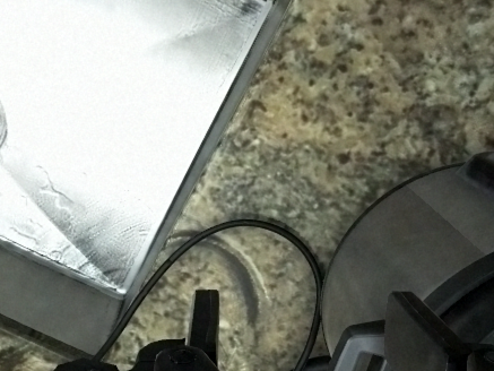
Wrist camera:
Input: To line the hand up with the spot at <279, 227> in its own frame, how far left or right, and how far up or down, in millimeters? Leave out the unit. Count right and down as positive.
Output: (+37, +62)
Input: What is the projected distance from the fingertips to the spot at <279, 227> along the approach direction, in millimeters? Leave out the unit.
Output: 287
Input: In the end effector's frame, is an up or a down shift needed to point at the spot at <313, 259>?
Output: down
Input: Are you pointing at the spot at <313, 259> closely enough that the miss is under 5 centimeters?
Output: Nope
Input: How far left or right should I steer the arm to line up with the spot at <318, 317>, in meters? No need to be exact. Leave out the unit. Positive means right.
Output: +0.07
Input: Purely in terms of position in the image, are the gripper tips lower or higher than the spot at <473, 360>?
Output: Higher
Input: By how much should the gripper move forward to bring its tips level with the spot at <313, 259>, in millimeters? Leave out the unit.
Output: 291
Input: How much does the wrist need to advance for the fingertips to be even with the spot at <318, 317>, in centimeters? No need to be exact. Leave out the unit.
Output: 28
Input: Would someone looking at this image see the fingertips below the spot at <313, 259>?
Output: Yep
